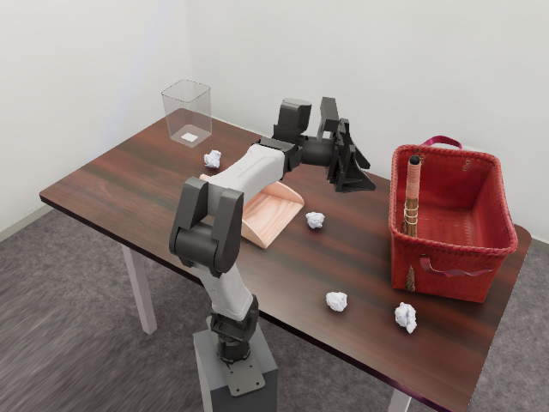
**Question:** I want to know how far the clear plastic bin located at 186,107 is from the camera.
**Answer:** 1.52 meters

**Question:** I want to know how far the red storage basket located at 459,241 is from the camera.
**Answer:** 1.30 meters

**Question:** I want to know how far the white crumpled paper ball located at 401,312 is from the camera.
**Answer:** 1.07 meters

**Question:** I want to know how far the broom located at 412,217 is from the camera.
**Answer:** 1.09 meters

**Question:** I want to know how far the point at 530,71 is from the camera.
**Answer:** 1.94 meters

**Question:** I want to know how far the point at 240,13 is from the camera.
**Answer:** 2.56 meters

**Question:** How far into the scene is the point at 250,87, counting from the camera?
**Answer:** 2.79 meters

**Question:** Which has the larger depth value, the point at 456,57 or the point at 315,408?
**Answer:** the point at 456,57

